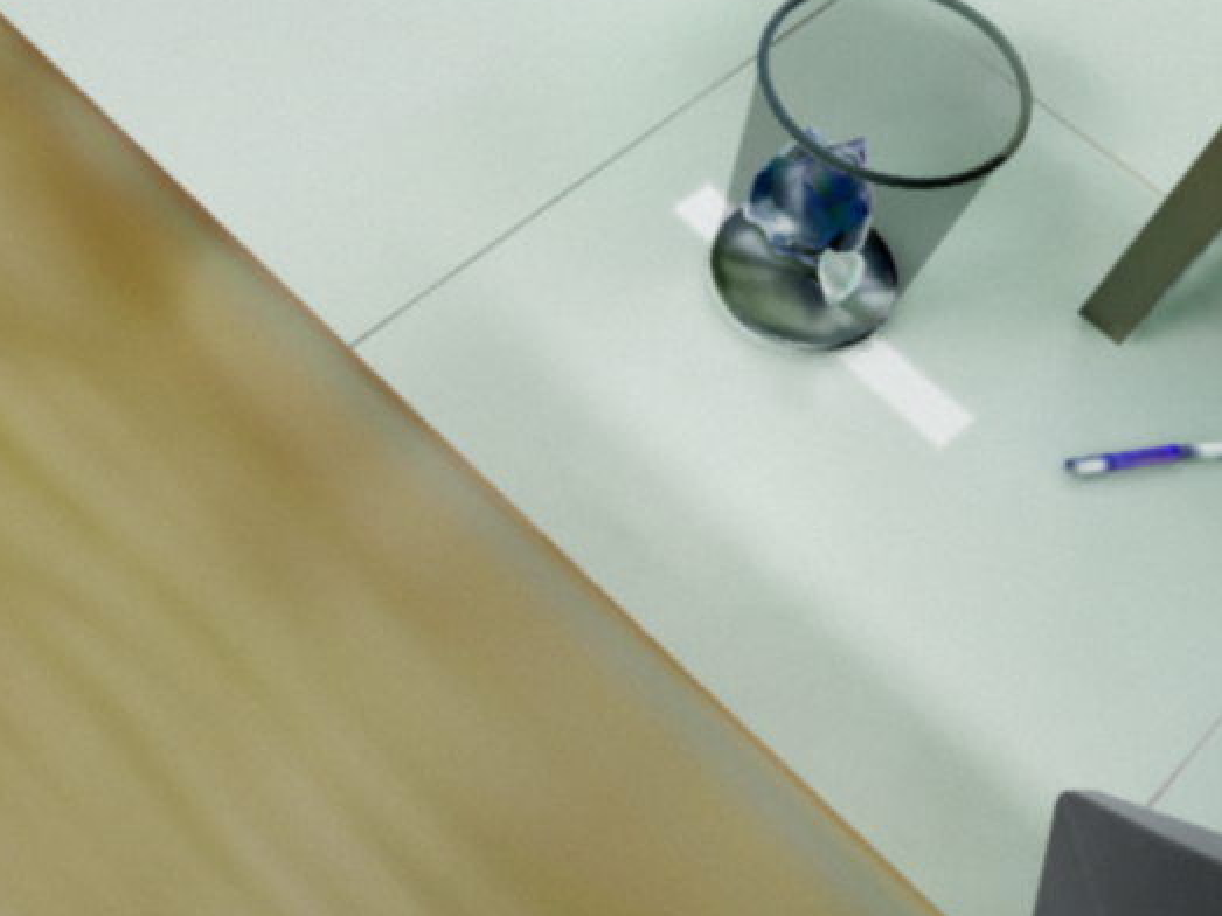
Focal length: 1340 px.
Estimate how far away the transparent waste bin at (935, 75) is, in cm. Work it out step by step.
Physical size: about 20.9 cm
Edges: (752, 89), (944, 235)
Size in pixels = sqrt((944 - 752)^2 + (235 - 89)^2) = 241 px
Distance = focal length * physical size / size in pixels = 1340 * 20.9 / 241 = 116.2 cm
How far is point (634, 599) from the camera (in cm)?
118.9
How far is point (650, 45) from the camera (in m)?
1.47
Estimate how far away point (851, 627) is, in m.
1.20
